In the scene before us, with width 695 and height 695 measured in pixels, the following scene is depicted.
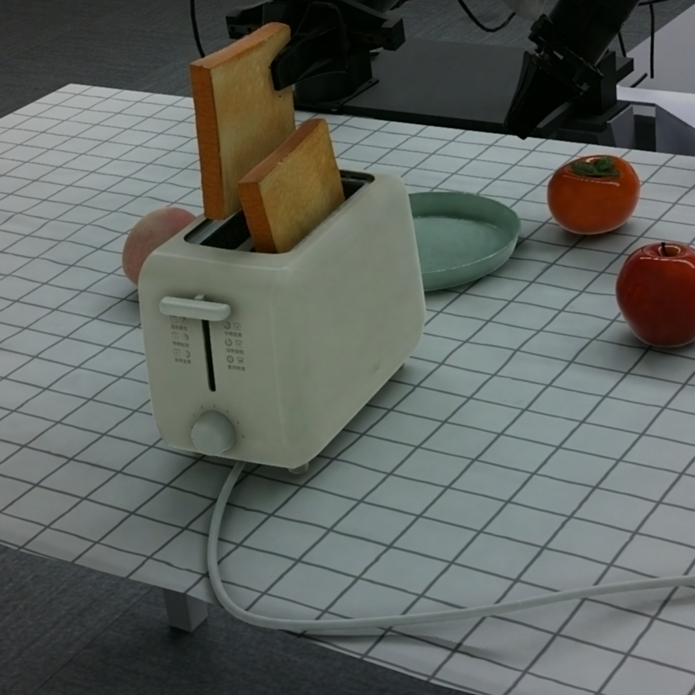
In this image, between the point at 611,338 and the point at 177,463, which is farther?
the point at 611,338

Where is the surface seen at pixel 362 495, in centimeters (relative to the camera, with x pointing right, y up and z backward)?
(1.1, -10.4, -119.9)

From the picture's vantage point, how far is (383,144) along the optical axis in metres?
1.807

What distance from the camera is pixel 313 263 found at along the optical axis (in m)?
1.175

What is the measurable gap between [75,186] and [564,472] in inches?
30.74

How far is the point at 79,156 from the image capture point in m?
1.872

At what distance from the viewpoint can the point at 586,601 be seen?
1.062 metres

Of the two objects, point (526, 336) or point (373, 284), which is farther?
point (526, 336)

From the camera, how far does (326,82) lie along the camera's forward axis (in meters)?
1.920

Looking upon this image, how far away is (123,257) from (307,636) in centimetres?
55.3

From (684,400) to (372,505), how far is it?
0.257 m

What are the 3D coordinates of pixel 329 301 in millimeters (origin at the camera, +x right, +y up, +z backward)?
(-13, 32, -1193)

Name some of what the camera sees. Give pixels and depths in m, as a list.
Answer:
- white power cord [215,578]: 1.115 m
- red apple [672,310]: 1.309 m
- orange persimmon [613,184]: 1.514 m

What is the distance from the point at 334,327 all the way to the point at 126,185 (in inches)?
25.05

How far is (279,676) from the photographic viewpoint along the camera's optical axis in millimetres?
2231

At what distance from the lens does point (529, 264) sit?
4.940ft

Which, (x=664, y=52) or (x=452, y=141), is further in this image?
(x=664, y=52)

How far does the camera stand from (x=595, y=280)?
1.464 metres
